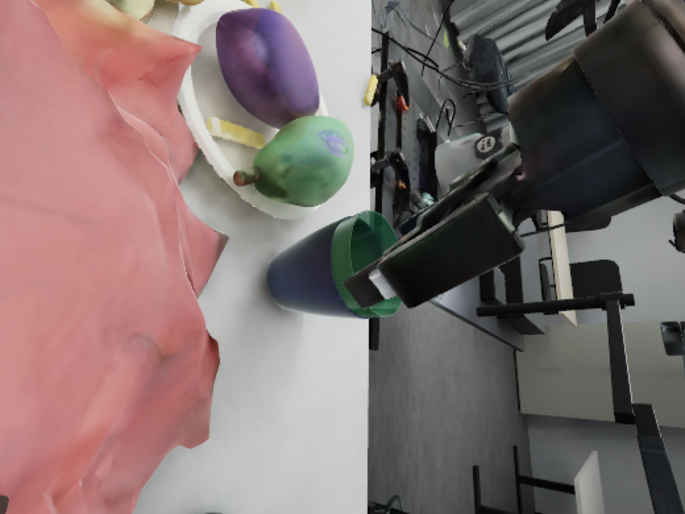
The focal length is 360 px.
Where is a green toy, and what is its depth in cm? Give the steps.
Location: (303, 166)
Opposite edges: (268, 198), (346, 125)
Apparent span = √((346 − 268)² + (198 − 125)²) = 107 px
Physical span ≈ 8.4 cm
Distance = focal length × physical span ÷ apparent span = 360 × 8.4 ÷ 107 = 28.3 cm
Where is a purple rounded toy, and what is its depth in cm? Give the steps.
Location: (260, 70)
Opposite edges: (225, 81), (307, 49)
Apparent span = √((307 − 225)² + (81 − 49)²) = 88 px
Physical span ≈ 6.8 cm
Distance = focal length × physical span ÷ apparent span = 360 × 6.8 ÷ 88 = 27.8 cm
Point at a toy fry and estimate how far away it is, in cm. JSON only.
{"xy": [221, 127], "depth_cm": 27.4}
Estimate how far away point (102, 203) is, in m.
0.132
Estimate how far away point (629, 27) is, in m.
0.130
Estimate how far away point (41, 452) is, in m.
0.122
